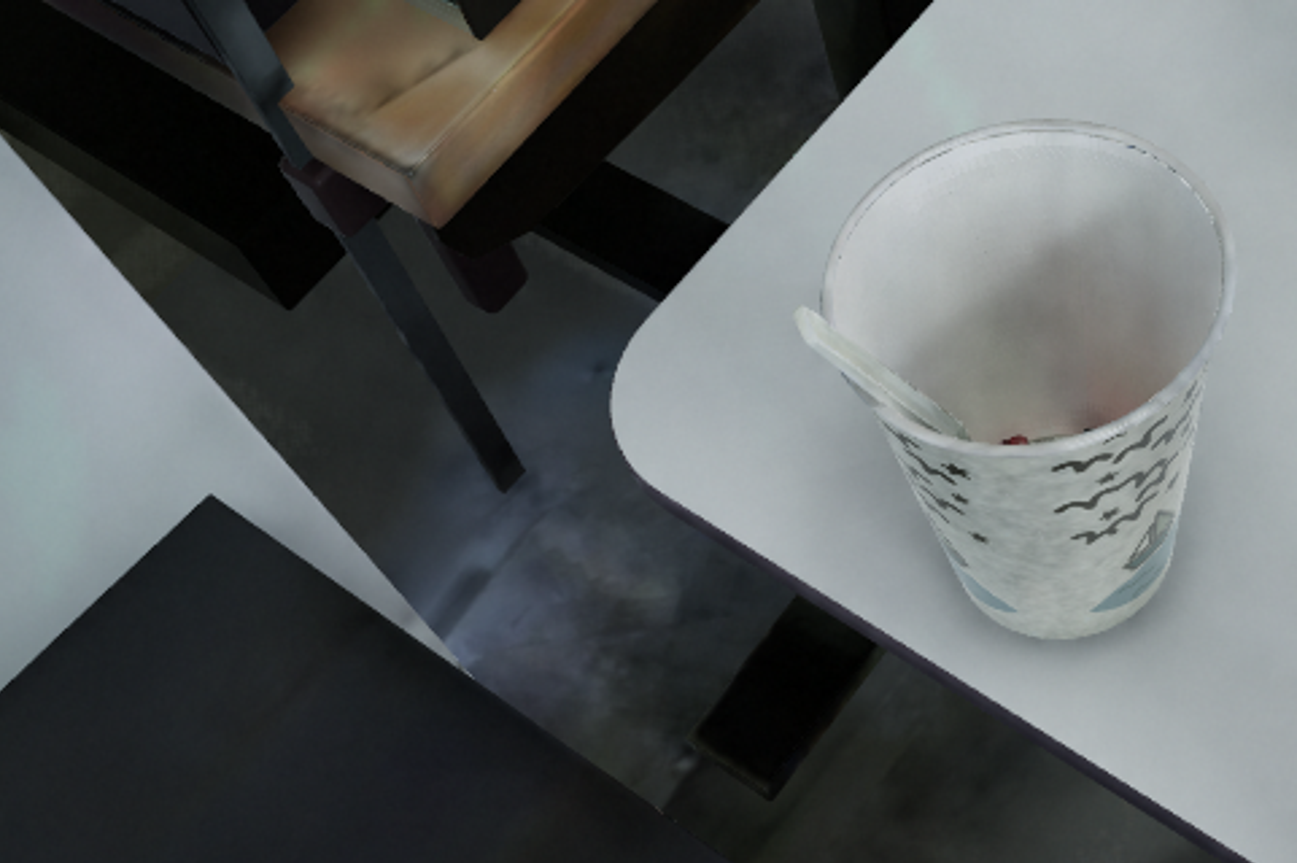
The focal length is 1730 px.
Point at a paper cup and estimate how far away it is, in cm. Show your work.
Position in the image: (1017, 257)
Edges: (957, 576), (1069, 119)
Span in the image = sqrt((1069 - 957)^2 + (576 - 119)^2) = 471 px
Real span: about 11.3 cm
Distance from the camera = focal length * real span / span in the image = 1730 * 11.3 / 471 = 41.5 cm
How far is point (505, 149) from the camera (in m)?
0.637
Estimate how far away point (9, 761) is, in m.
0.794
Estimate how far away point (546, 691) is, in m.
1.330
